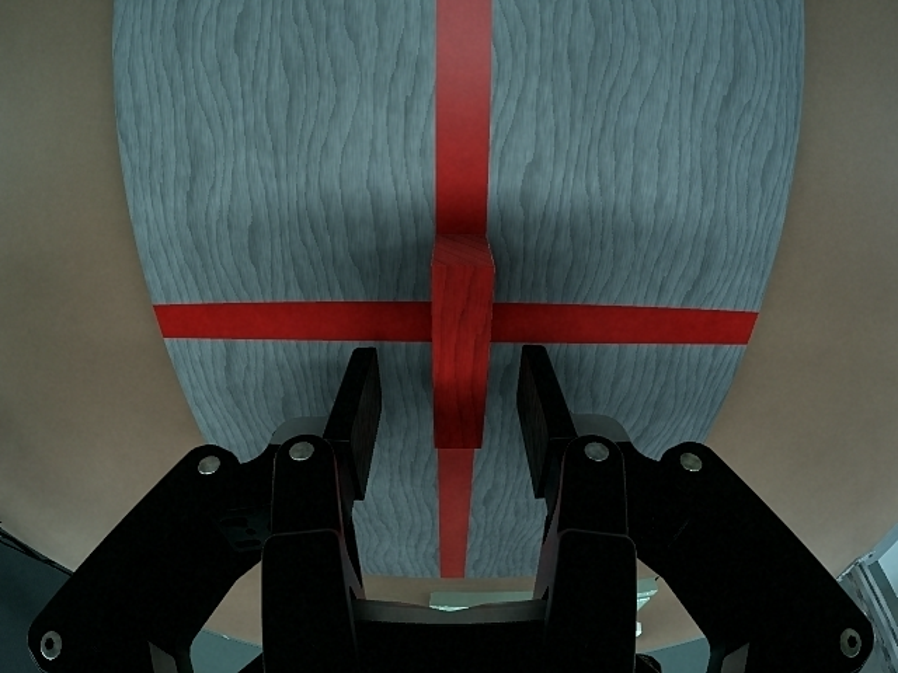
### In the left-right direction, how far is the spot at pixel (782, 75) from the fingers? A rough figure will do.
right 10 centimetres

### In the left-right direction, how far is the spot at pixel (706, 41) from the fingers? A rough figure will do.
right 7 centimetres

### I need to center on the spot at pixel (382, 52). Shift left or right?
left

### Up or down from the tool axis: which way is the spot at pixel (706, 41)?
up

